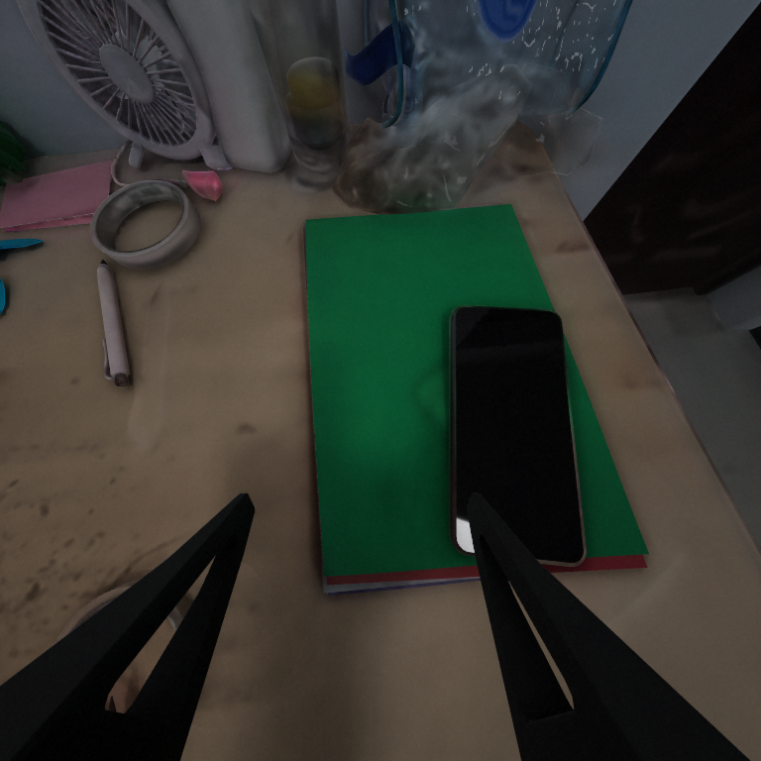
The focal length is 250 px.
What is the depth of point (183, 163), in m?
0.284
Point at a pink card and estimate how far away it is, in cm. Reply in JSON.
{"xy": [81, 195], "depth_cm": 26.8}
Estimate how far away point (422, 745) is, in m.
0.134
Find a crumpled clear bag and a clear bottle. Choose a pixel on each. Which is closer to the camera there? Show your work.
Crumpled clear bag: at (436, 183), depth ≈ 22.5 cm
Clear bottle: at (312, 36), depth ≈ 17.9 cm
Depths: 17.9 < 22.5
Closer: clear bottle
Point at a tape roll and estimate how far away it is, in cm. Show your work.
Position in the image: (103, 226)
Opposite edges: (112, 258), (181, 189)
Apparent span = √((181 − 112)² + (258 − 189)²) = 98 px
True span ≈ 9.1 cm
Depth = focal length × true span / apparent span = 250 × 9.1 / 98 = 23.2 cm
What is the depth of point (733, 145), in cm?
50.9
